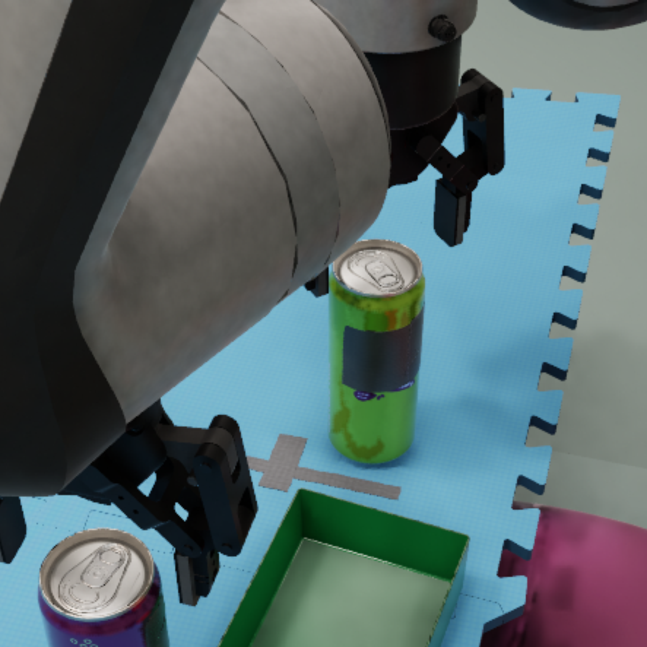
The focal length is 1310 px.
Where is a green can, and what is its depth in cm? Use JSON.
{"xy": [357, 339], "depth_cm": 77.9}
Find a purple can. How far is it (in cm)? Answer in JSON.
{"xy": [110, 592], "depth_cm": 60.4}
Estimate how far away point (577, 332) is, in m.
1.58
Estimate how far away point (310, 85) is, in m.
0.36
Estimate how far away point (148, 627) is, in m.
0.61
